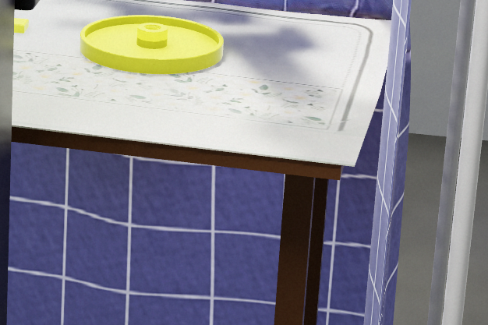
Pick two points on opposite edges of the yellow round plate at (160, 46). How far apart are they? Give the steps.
Real size ≈ 19.0 cm
Edges: (80, 40), (222, 48)
Size in pixels = sqrt((222 - 80)^2 + (48 - 40)^2) = 142 px
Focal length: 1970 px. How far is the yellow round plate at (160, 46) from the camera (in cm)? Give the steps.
Distance from the camera = focal length * real size / size in pixels = 1970 * 19.0 / 142 = 263.6 cm
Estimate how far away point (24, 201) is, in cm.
305.1
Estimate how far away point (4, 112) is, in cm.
215.9
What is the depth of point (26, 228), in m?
3.067
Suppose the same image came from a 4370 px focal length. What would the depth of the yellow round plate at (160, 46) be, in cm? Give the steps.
Distance from the camera = focal length * real size / size in pixels = 4370 * 19.0 / 142 = 584.7 cm
